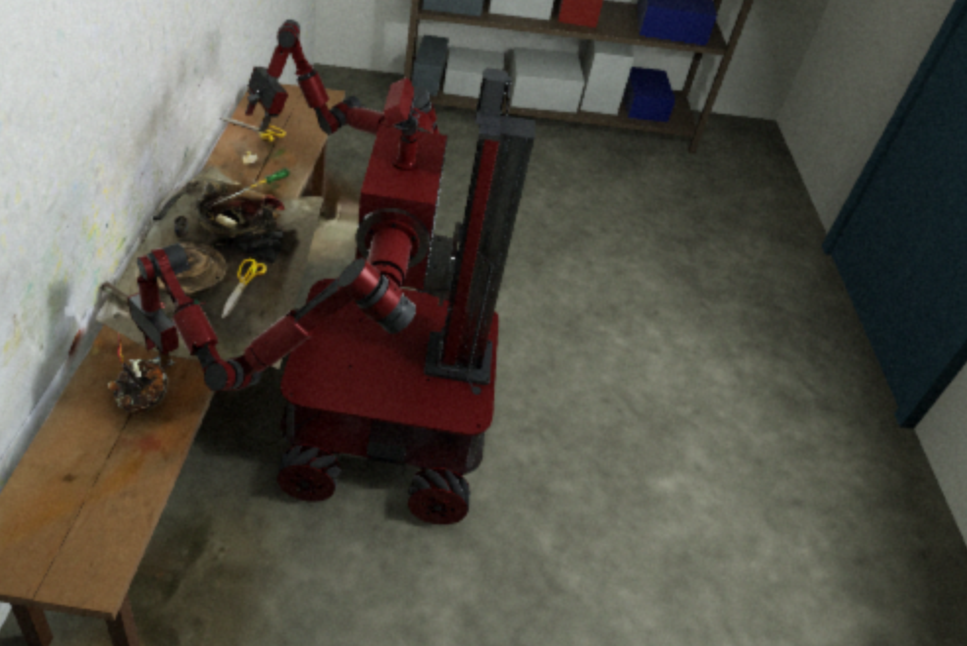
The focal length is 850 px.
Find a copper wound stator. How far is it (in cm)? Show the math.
Location: (140, 376)
Opposite edges: (115, 399), (144, 361)
Size in pixels = sqrt((144 - 115)**2 + (399 - 361)**2) = 48 px
True size ~ 11.4 cm
Distance from the camera = focal length * true size / size in pixels = 850 * 11.4 / 48 = 201.9 cm
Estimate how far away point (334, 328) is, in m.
2.571
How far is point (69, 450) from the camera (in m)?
1.974
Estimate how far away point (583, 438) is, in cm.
274.7
